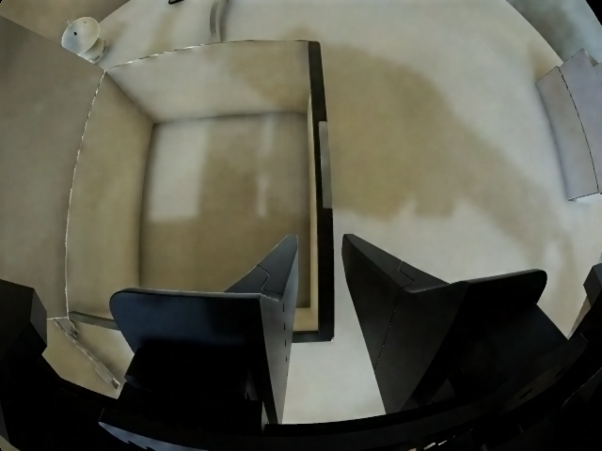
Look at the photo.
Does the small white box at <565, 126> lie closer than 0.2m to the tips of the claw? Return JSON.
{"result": false}
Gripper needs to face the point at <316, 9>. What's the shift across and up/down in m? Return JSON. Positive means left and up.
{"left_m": -0.017, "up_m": 0.176}
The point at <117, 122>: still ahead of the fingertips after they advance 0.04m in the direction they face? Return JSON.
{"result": true}
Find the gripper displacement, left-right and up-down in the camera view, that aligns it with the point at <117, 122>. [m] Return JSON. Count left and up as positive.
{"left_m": 0.128, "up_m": 0.062}
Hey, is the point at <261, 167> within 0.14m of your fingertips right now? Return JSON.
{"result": true}
